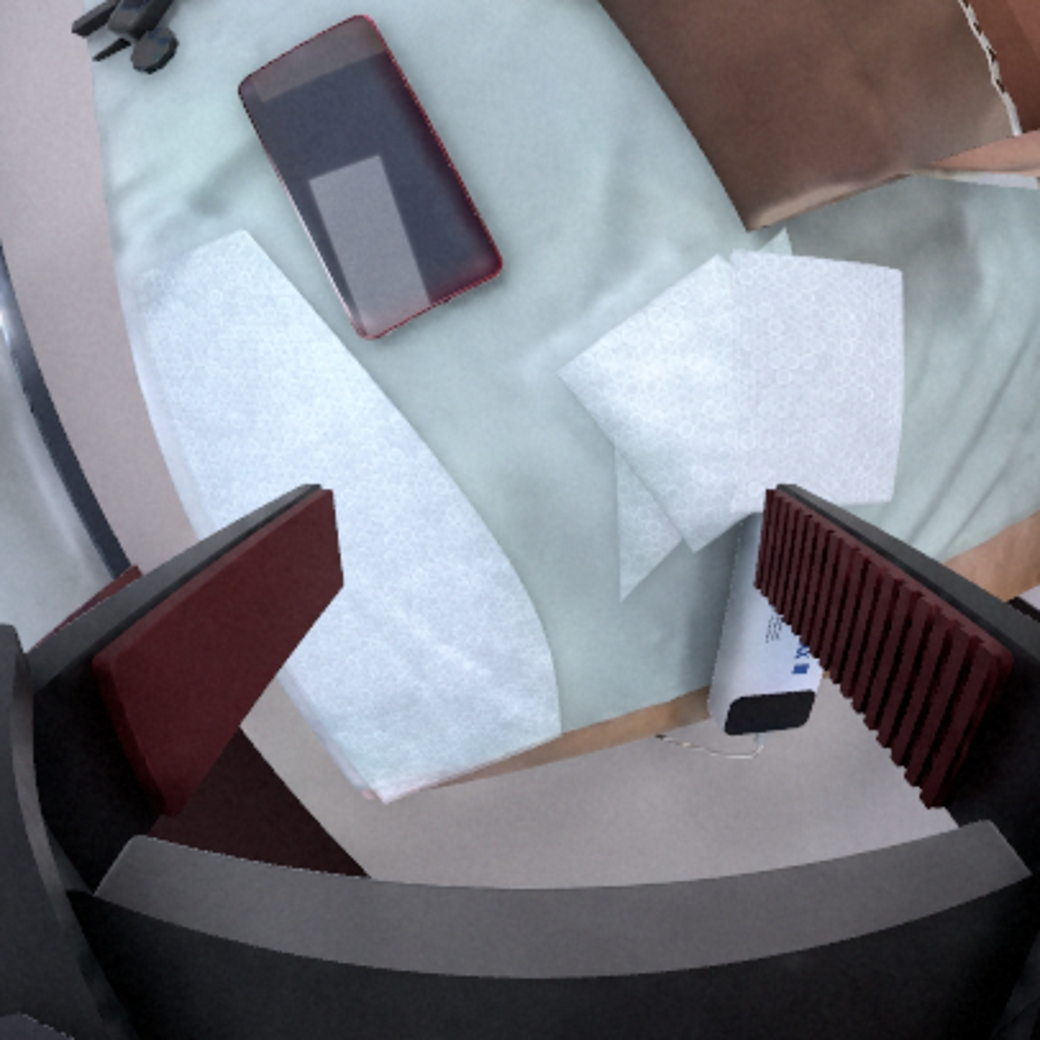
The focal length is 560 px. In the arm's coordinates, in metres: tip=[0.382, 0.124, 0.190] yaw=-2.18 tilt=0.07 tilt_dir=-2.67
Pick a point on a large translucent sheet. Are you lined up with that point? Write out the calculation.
Large translucent sheet: at (285, 403)
Spot straight below the gripper: (524, 415)
Error right in the picture ≈ -0.121 m
Error up in the picture ≈ 0.013 m
Picture right, in the arm's axes = (cos(yaw), sin(yaw)) = (cos(-2.18), sin(-2.18)) = (-0.572, -0.820)
Picture up, in the arm's axes = (-sin(yaw), cos(yaw)) = (0.820, -0.572)
Move = error right × picture right + error up × picture up = -0.121 × (-0.572, -0.820) + 0.013 × (0.820, -0.572) = (0.080, 0.092) m
Goal = tip + move = (0.382, 0.124) + (0.080, 0.092) = (0.462, 0.216) m
Length of the move = √(0.080² + 0.092²) = 0.122 m
Lined up (within 0.02 m)? 0.122 ≥ 0.02, so no
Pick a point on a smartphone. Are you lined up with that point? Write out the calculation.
Smartphone: at (334, 152)
Spot straight below the gripper: (524, 415)
Error right in the picture ≈ -0.092 m
Error up in the picture ≈ 0.139 m
Picture right, in the arm's axes = (cos(yaw), sin(yaw)) = (cos(-2.18), sin(-2.18)) = (-0.572, -0.820)
Picture up, in the arm's axes = (-sin(yaw), cos(yaw)) = (0.820, -0.572)
Move = error right × picture right + error up × picture up = -0.092 × (-0.572, -0.820) + 0.139 × (0.820, -0.572) = (0.167, -0.004) m
Goal = tip + move = (0.382, 0.124) + (0.167, -0.004) = (0.549, 0.120) m
Length of the move = √(0.167² + (-0.004)²) = 0.167 m
Lined up (within 0.02 m)? 0.167 ≥ 0.02, so no
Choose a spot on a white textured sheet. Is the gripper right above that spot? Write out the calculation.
White textured sheet: at (815, 398)
Spot straight below the gripper: (524, 415)
Error right in the picture ≈ 0.141 m
Error up in the picture ≈ 0.018 m
Picture right, in the arm's axes = (cos(yaw), sin(yaw)) = (cos(-2.18), sin(-2.18)) = (-0.572, -0.820)
Picture up, in the arm's axes = (-sin(yaw), cos(yaw)) = (0.820, -0.572)
Move = error right × picture right + error up × picture up = 0.141 × (-0.572, -0.820) + 0.018 × (0.820, -0.572) = (-0.066, -0.126) m
Goal = tip + move = (0.382, 0.124) + (-0.066, -0.126) = (0.316, -0.002) m
Length of the move = √((-0.066)² + (-0.126)²) = 0.142 m
Lined up (within 0.02 m)? 0.142 ≥ 0.02, so no
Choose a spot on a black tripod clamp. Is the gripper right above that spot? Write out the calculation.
Black tripod clamp: at (147, 60)
Spot straight below the gripper: (524, 415)
Error right in the picture ≈ -0.212 m
Error up in the picture ≈ 0.229 m
Picture right, in the arm's axes = (cos(yaw), sin(yaw)) = (cos(-2.18), sin(-2.18)) = (-0.572, -0.820)
Picture up, in the arm's axes = (-sin(yaw), cos(yaw)) = (0.820, -0.572)
Move = error right × picture right + error up × picture up = -0.212 × (-0.572, -0.820) + 0.229 × (0.820, -0.572) = (0.309, 0.043) m
Goal = tip + move = (0.382, 0.124) + (0.309, 0.043) = (0.691, 0.167) m
Length of the move = √(0.309² + 0.043²) = 0.312 m
Lined up (within 0.02 m)? 0.312 ≥ 0.02, so no
